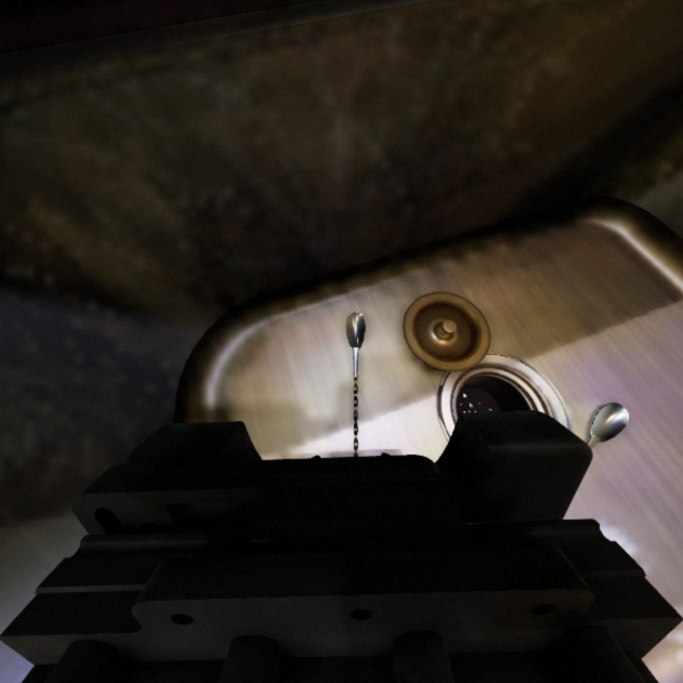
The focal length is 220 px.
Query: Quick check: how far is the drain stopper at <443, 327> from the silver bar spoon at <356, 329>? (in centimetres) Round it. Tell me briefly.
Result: approx 8 cm
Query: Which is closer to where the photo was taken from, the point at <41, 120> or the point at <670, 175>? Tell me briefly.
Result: The point at <41, 120>.
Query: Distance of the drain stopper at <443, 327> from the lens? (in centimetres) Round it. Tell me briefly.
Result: 20 cm.
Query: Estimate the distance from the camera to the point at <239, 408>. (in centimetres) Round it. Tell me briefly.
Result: Roughly 20 cm from the viewpoint.
